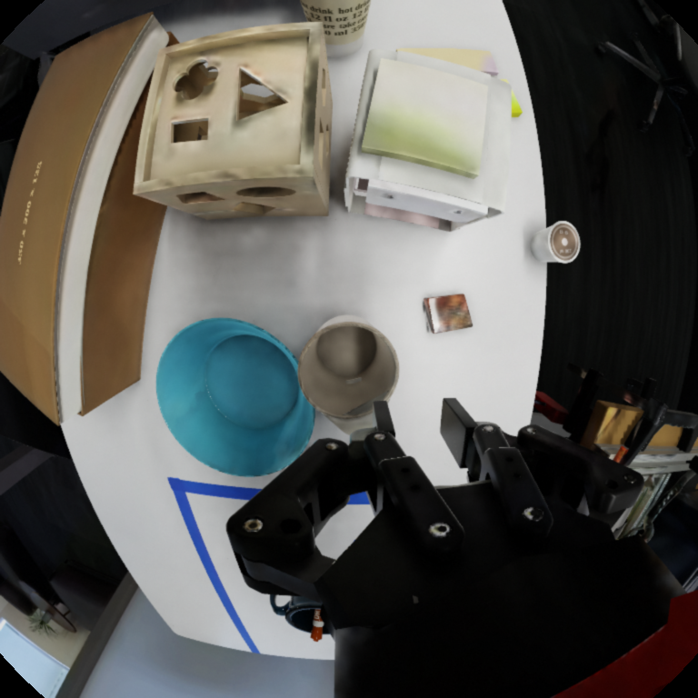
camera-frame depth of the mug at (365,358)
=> Around 36 cm
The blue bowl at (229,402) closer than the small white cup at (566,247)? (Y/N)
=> N
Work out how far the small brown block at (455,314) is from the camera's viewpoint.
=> Around 33 cm
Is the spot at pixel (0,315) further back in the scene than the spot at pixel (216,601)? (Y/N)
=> N
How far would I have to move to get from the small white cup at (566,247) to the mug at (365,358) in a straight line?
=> Around 26 cm
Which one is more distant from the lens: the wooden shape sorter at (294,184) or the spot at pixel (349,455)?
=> The wooden shape sorter at (294,184)
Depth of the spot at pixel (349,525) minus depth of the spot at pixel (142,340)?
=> Around 7 cm
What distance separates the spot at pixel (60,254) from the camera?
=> Around 18 cm
